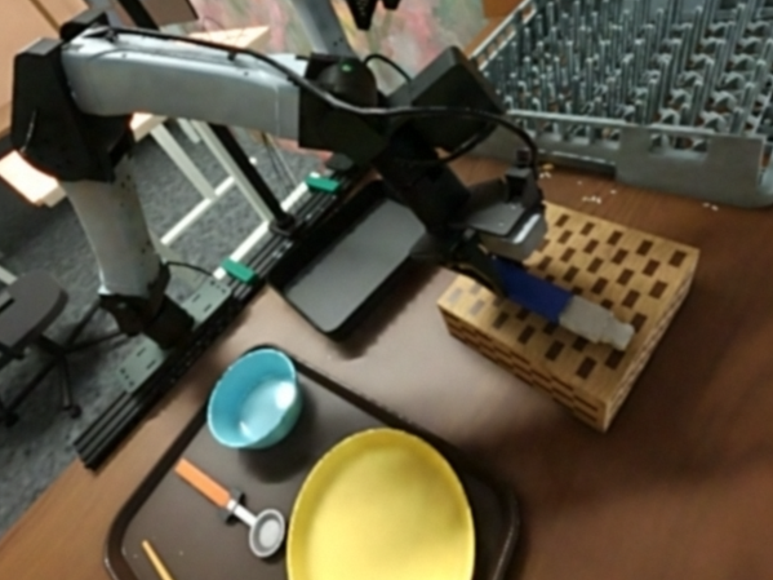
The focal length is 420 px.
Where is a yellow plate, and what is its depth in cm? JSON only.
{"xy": [367, 522], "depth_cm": 41.7}
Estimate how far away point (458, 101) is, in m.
0.338
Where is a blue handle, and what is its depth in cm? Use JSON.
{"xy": [531, 288], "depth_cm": 41.5}
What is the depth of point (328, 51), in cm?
68.7
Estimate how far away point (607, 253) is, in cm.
45.1
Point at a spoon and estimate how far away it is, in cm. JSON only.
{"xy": [262, 528], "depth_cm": 44.6}
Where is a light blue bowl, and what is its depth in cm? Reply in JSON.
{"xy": [256, 416], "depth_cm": 54.1}
